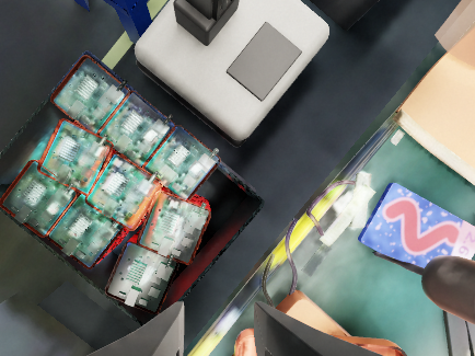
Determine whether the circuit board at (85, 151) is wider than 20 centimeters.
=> No
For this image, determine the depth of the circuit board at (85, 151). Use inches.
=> It's roughly 19.6 inches from the lens.
